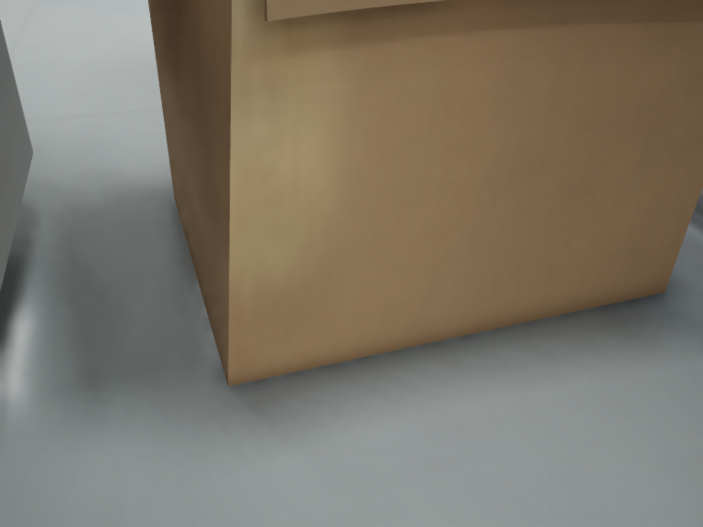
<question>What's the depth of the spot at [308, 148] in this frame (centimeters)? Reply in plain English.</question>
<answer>The spot at [308, 148] is at a depth of 28.1 cm.</answer>
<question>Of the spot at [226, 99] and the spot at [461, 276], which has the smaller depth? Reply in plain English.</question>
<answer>In this photo, of the spot at [226, 99] and the spot at [461, 276], the one closer to the camera is the spot at [226, 99].</answer>
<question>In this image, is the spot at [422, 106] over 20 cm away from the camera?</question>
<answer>yes</answer>
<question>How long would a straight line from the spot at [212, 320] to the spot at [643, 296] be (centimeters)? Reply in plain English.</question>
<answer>The spot at [212, 320] and the spot at [643, 296] sit about 24.2 cm from each other.</answer>
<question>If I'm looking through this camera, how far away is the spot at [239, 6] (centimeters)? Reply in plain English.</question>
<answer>The camera is separated from the spot at [239, 6] by 24.1 cm.</answer>
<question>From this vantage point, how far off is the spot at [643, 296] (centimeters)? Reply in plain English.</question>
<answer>Along the camera's viewing axis, the spot at [643, 296] is 39.3 cm out.</answer>
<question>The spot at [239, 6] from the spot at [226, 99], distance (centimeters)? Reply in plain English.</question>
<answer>The 3D distance between the spot at [239, 6] and the spot at [226, 99] comes to 3.5 cm.</answer>
